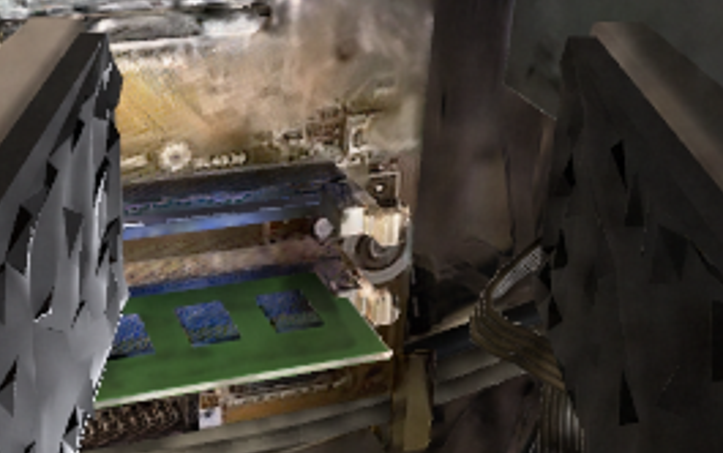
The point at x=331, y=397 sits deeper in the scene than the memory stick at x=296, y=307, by 0.036 m.
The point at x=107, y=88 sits 0.084 m from the camera.
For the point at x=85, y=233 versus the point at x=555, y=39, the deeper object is the point at x=555, y=39.
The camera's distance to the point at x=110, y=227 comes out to 0.085 m.
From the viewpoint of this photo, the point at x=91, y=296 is 0.078 m away.
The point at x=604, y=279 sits 0.074 m from the camera.
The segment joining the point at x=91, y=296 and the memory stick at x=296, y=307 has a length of 0.119 m.
